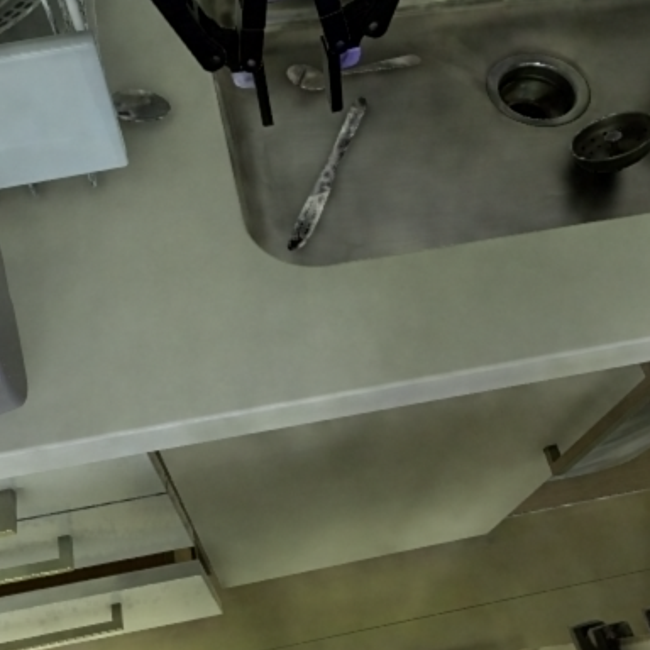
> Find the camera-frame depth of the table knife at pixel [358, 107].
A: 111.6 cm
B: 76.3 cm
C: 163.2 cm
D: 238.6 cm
B
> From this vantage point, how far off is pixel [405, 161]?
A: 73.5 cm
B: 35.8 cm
A
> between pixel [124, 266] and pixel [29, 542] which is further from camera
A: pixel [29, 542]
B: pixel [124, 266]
A
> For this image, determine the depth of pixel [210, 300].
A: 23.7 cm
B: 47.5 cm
B
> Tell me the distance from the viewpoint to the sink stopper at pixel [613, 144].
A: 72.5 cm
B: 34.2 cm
A
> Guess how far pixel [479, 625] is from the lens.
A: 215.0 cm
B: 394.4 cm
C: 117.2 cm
C
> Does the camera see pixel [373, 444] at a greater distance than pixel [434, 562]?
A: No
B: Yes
A
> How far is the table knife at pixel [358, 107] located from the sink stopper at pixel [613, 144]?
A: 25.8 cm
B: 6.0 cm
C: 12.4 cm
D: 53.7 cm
A
